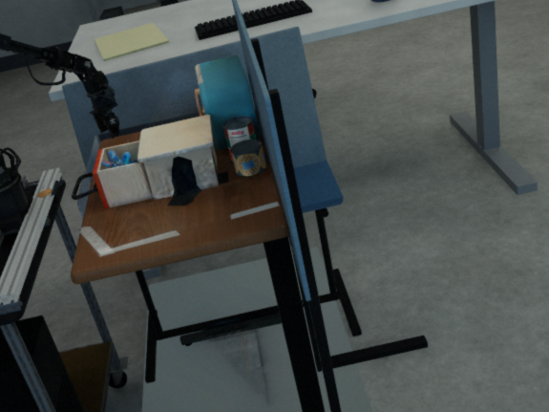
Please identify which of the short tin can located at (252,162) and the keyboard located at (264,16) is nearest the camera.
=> the short tin can
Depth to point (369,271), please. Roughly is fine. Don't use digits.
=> seven feet
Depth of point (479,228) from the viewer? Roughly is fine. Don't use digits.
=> seven feet
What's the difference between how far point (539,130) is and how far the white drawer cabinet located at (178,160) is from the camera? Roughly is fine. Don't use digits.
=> five feet
